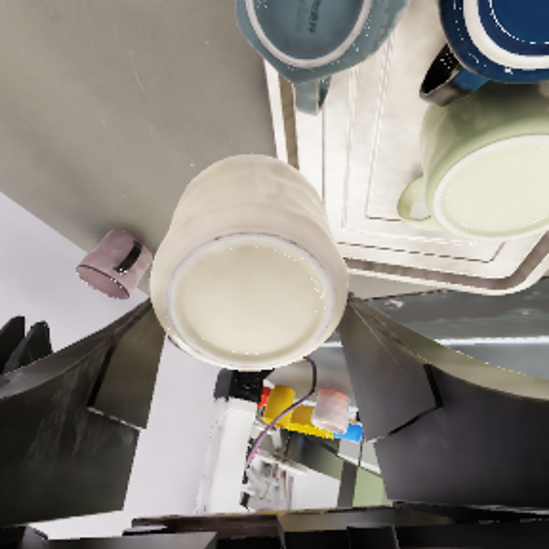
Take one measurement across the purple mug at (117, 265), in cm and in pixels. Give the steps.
Actual span ≈ 8.3 cm
Edge pixels: (97, 246), (137, 283)
Span in the image = √((137 - 97)² + (283 - 246)²) = 54 px
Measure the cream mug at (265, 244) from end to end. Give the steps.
Actual span ≈ 10.1 cm
Edge pixels: (214, 364), (298, 171)
Span in the image = √((298 - 214)² + (364 - 171)²) = 210 px
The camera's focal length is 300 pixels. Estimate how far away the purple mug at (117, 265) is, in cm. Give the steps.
Distance from the camera = focal length · actual span / span in the image = 300 · 8.3 / 54 = 46.1 cm
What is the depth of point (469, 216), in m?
0.184
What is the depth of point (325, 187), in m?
0.303
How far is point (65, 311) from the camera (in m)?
0.624
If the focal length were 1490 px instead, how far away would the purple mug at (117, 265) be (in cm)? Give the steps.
Distance from the camera = focal length · actual span / span in the image = 1490 · 8.3 / 54 = 229.0 cm
